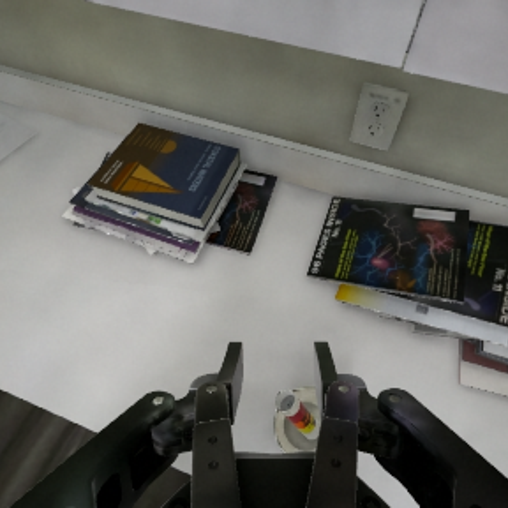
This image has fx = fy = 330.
What's the left-right and up-down distance between where the gripper is pointing and the surface at (311,392)? I need it in m. Reply in plain English.
You point straight at the surface at (311,392) after moving 0.042 m right and 0.207 m down.

What's the left-right and up-down distance between where the gripper is pointing and the surface at (256,397)? I need it in m. Reply in plain English.
You point straight at the surface at (256,397) after moving 0.042 m left and 0.256 m down.

What's the left-right and up-down distance between where the gripper is pointing and the surface at (438,14)? I need it in m. Reply in plain English.
You point straight at the surface at (438,14) after moving 0.071 m right and 0.165 m up.

Robot, how far forward along the approach axis is the surface at (256,397) from your fingertips? I need it in m. Reply in plain English.
Only counting the approach direction, the surface at (256,397) is forward of the fingertip plane by 0.307 m.

How far past the fingertips, in the pointing direction, is the surface at (311,392)? I need it in m. Reply in plain English.
Measured along the approach axis, the fingertips are short of the surface at (311,392) by 0.254 m.

